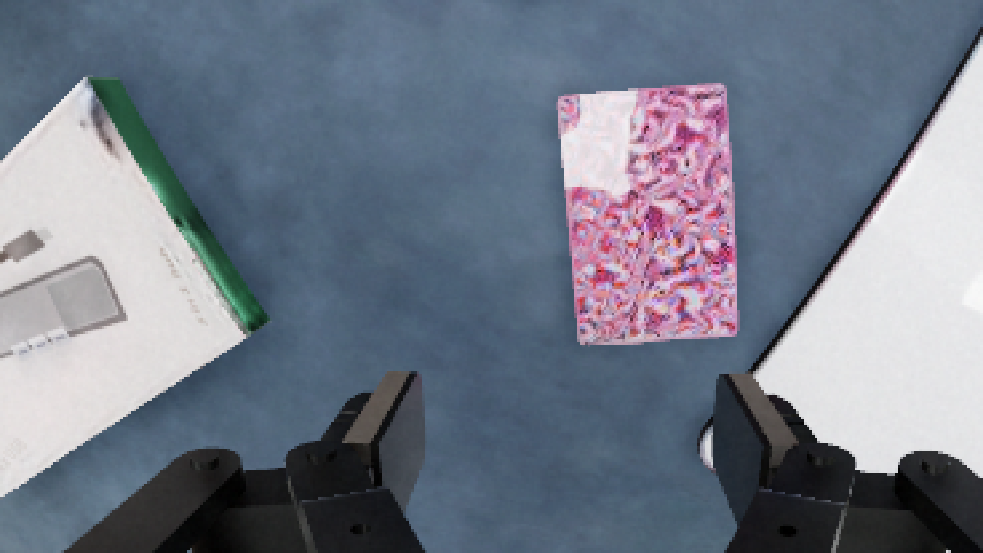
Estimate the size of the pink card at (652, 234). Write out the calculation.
True span ≈ 8.6 cm
Opposite edges: (641, 88), (660, 338)
Span in pixels = sqrt((660 - 641)^2 + (338 - 88)^2) = 251 px
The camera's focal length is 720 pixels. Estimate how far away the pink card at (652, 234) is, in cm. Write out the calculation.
Depth = focal length * true span / span in pixels = 720 * 8.6 / 251 = 24.7 cm
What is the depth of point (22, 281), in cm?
22.9
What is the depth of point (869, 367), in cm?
24.0
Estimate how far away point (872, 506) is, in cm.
9.8
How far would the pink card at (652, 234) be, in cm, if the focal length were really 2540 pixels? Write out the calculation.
Depth = focal length * true span / span in pixels = 2540 * 8.6 / 251 = 87.0 cm
